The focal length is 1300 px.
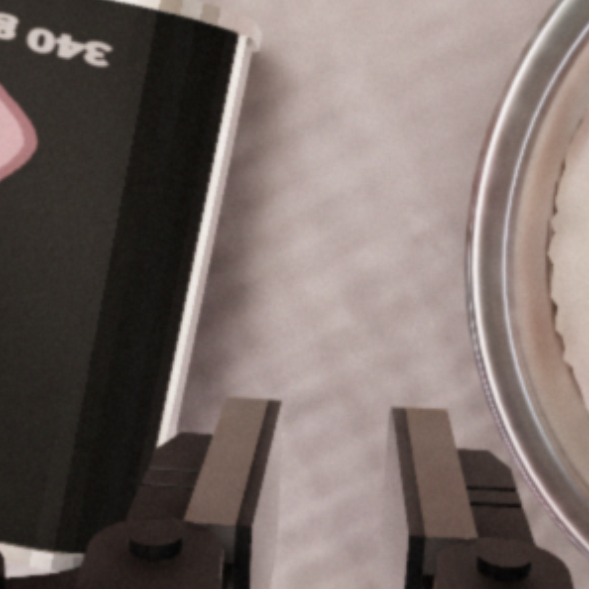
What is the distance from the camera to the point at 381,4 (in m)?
0.247

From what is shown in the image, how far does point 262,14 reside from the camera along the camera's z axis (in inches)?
9.77

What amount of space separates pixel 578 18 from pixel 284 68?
0.216 ft

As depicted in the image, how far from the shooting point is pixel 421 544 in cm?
12.2

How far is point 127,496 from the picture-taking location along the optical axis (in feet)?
0.699

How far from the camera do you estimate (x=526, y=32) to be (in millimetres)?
247

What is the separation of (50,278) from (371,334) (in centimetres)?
7.3

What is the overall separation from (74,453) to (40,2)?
0.070 m

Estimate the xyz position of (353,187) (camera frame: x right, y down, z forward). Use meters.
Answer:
(0.012, -0.021, 0.251)

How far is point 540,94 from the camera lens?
20.3cm

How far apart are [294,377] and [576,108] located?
0.250 feet

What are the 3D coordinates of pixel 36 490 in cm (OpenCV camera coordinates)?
(-4.1, 3.1, 20.7)

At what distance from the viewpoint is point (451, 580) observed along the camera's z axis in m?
0.112

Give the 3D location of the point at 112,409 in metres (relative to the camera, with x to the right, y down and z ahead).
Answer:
(-0.029, 0.018, 0.208)

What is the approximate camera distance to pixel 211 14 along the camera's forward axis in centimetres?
20.3

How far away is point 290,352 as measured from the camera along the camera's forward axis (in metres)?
0.254
